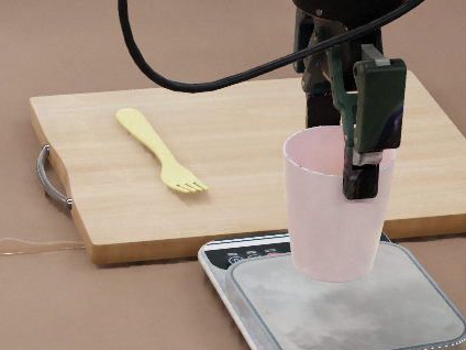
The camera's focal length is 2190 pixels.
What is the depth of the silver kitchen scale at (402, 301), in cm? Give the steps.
Actual size: about 14.9 cm
Edges: (235, 322), (449, 298)
Size in the image = sqrt((449 - 235)^2 + (322 - 298)^2) = 215 px
Depth = focal length * actual size / size in the image = 2190 * 14.9 / 215 = 151.8 cm
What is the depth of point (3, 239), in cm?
163.9
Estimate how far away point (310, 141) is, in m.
1.478
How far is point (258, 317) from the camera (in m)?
1.492
